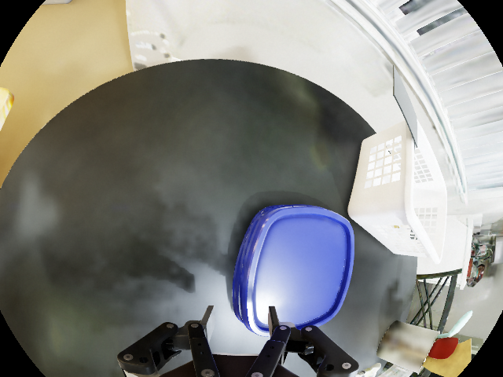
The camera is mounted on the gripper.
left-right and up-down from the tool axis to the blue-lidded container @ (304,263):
right 75 mm, up 38 mm
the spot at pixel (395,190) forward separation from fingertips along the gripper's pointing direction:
28 mm
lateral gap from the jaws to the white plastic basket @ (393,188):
right 200 mm
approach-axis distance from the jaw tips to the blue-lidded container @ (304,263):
52 mm
